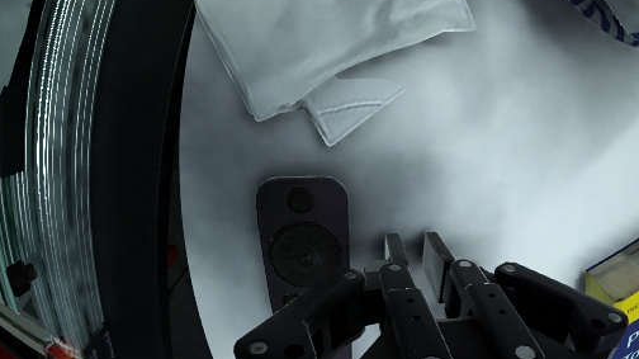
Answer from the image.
tool-frame planar gripper move to the spot at pixel (582, 278): Right by 135 mm, down by 30 mm
range to the spot at pixel (165, 296) from gripper tips: 166 mm
the spot at pixel (582, 278) forward distance from tips along the approach axis: 5 mm
